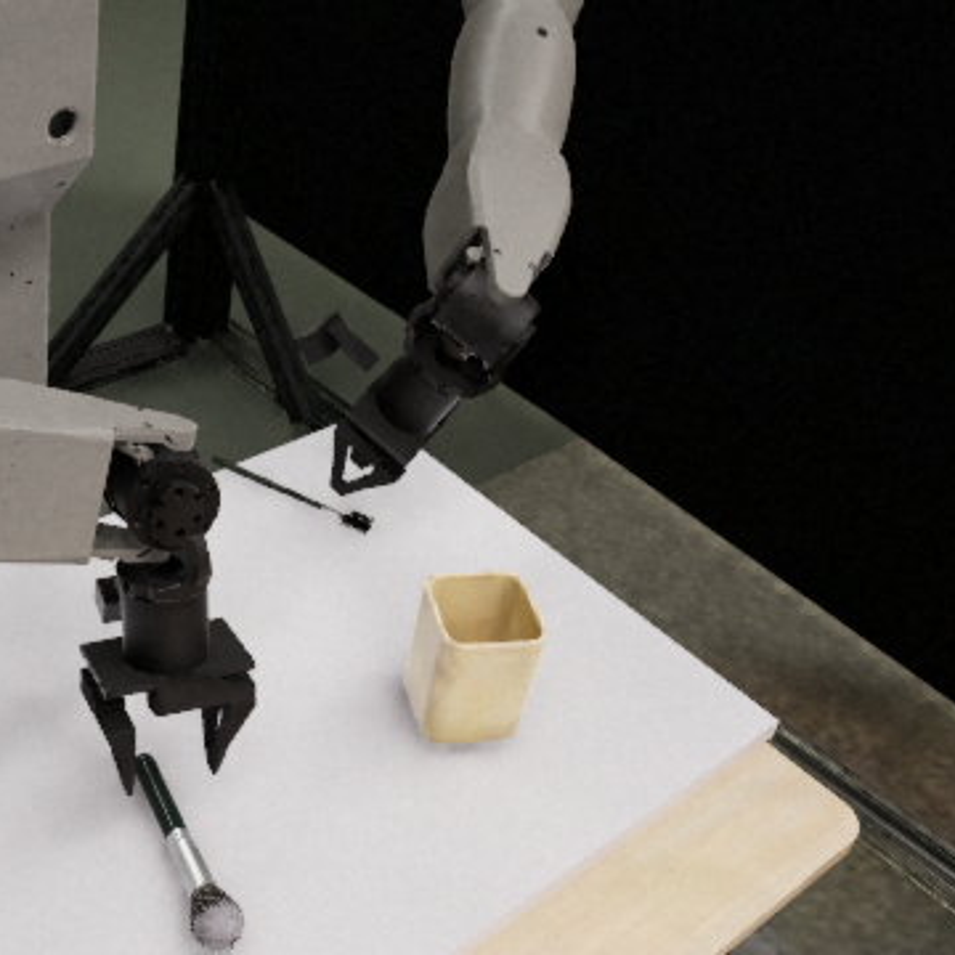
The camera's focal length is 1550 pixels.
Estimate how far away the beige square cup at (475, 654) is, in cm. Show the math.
True size ≈ 13.2 cm
Endpoints: (458, 742), (493, 570)
Size in pixels = √((493 - 458)² + (742 - 570)²) = 176 px
Depth = focal length × true size / size in pixels = 1550 × 13.2 / 176 = 116.2 cm
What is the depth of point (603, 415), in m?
2.62
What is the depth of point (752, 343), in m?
2.35
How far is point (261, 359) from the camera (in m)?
2.75
